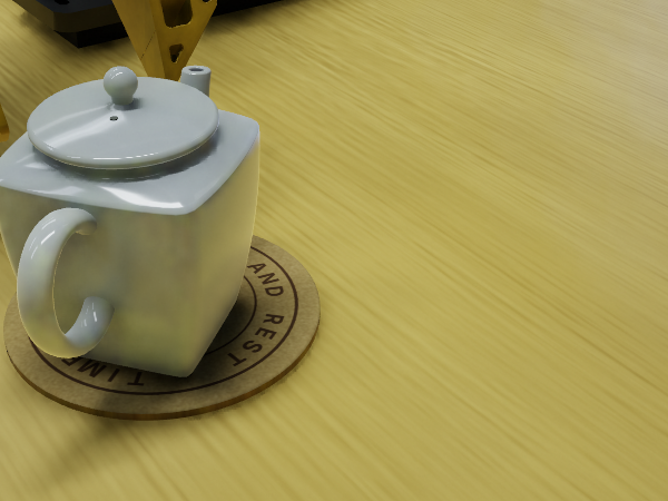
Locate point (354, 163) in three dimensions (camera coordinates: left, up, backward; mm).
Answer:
(-8, 36, -410)

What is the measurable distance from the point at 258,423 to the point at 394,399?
0.133 feet

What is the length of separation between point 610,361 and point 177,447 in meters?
0.135

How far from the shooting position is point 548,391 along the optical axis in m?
0.296

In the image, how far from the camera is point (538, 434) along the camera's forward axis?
0.921 feet

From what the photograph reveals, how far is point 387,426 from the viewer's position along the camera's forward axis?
0.926 feet

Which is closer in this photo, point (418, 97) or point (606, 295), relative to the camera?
point (606, 295)

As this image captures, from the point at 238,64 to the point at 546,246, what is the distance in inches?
7.95

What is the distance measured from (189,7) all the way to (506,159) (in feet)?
0.475

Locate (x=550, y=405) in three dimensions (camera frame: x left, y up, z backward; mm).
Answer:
(-63, -45, -291)

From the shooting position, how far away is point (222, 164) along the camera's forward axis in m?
0.266

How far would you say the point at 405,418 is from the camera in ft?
0.936

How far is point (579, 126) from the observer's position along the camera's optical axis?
17.43 inches

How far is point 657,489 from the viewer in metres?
0.265

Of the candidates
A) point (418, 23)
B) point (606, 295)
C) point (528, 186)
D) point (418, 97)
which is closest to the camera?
point (606, 295)

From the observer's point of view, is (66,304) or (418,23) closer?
(66,304)

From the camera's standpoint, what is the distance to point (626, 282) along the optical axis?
34.4 centimetres
